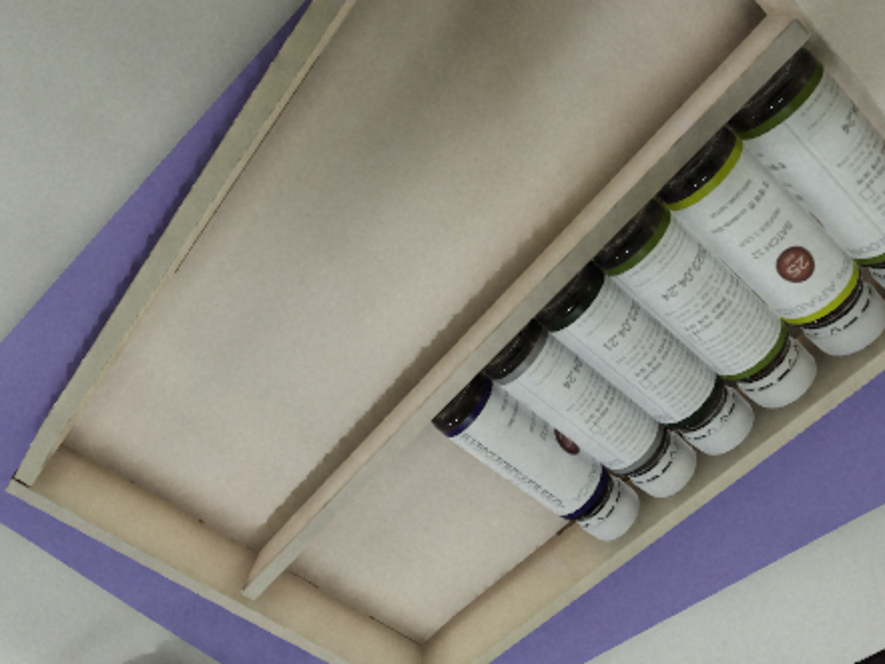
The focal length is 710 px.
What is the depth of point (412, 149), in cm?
20.3
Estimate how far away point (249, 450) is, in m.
0.258
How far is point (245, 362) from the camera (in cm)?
23.9
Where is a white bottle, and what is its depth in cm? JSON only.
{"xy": [582, 307], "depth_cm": 20.1}
